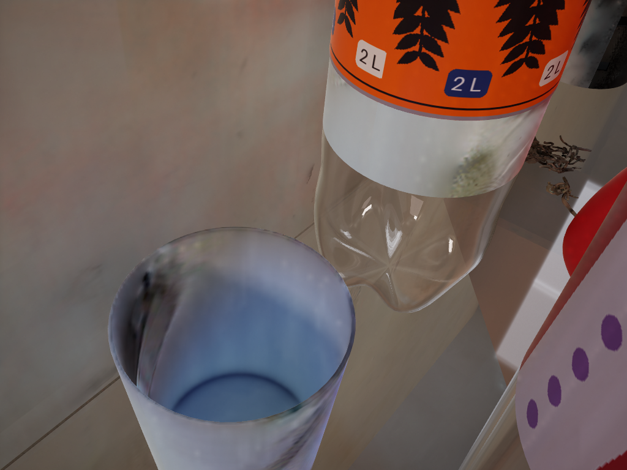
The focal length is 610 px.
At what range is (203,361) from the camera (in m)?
0.301

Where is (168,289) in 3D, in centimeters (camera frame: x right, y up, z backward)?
(-6.1, -2.3, -25.4)

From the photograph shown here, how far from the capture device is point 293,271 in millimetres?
258

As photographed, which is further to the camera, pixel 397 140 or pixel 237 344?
pixel 237 344

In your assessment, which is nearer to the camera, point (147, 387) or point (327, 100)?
point (147, 387)

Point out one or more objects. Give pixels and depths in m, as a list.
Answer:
- round container (185, 355): 0.289 m

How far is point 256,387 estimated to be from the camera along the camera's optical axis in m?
0.312

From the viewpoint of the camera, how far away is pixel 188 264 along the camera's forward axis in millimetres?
254

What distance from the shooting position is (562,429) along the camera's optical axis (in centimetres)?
13.1

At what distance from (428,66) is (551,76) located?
55mm

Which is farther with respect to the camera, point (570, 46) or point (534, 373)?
point (570, 46)

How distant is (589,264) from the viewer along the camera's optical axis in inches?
5.02

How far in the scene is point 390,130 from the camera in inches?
10.00

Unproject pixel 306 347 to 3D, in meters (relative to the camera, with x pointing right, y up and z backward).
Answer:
(-0.003, -0.052, -0.280)

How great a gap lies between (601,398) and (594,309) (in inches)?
0.67

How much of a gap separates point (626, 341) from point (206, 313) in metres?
0.201

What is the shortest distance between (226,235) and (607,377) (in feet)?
0.545

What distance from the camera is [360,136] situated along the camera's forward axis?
0.267 m
